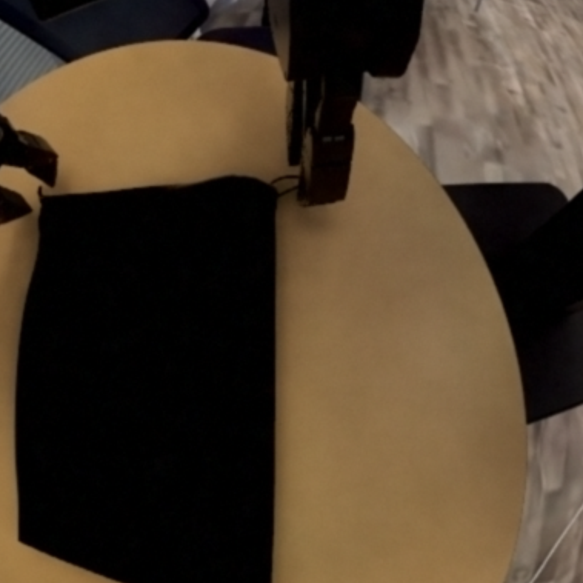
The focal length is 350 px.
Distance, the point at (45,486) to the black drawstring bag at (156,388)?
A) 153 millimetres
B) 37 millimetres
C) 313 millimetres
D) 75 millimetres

A) 153 millimetres

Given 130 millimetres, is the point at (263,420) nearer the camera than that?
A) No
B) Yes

A) No

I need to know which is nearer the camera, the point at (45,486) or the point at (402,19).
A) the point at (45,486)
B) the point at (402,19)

B) the point at (402,19)

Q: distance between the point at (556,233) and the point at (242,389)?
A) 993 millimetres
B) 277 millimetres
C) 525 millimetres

C) 525 millimetres

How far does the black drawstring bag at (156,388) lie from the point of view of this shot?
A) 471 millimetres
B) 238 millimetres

B) 238 millimetres

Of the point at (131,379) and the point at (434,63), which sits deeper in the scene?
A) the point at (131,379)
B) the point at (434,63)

B) the point at (434,63)

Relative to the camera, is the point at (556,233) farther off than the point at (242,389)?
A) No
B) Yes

B) Yes

